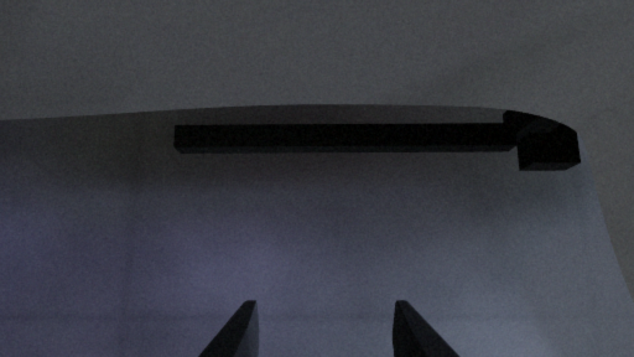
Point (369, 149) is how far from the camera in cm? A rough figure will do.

~60 centimeters

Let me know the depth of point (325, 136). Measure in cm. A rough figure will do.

~59 centimeters

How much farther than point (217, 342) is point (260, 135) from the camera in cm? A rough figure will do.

~49 centimeters

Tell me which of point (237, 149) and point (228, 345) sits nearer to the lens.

point (228, 345)

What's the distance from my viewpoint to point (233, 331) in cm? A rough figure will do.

~10 centimeters

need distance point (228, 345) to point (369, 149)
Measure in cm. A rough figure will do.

~52 centimeters

